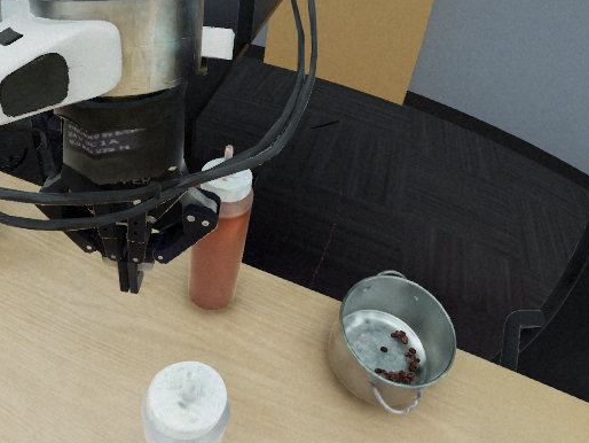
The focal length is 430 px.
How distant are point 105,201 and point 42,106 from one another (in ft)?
0.165

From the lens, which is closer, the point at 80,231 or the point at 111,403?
the point at 80,231

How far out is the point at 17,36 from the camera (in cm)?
14.5

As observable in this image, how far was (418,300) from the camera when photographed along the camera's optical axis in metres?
0.425

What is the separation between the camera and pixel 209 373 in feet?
0.667

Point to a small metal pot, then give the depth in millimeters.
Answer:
(431,342), 419 millimeters

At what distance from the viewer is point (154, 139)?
21.1 centimetres

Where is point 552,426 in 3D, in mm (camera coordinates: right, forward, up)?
(313, 397, -215)

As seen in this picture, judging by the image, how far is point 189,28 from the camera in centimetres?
18.1

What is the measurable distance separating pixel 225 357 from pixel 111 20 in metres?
0.308

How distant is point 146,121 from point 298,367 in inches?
10.88

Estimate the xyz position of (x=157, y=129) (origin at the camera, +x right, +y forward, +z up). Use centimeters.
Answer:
(-6.9, 20.9, 4.9)

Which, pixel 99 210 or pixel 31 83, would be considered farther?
pixel 99 210

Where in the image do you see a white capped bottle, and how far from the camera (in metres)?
(214,267), 0.362 metres

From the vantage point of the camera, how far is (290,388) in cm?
36.9

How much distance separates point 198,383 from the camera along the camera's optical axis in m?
0.198

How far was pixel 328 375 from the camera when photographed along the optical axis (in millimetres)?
388

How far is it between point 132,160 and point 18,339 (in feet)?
0.831

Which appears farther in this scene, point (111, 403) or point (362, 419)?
point (362, 419)
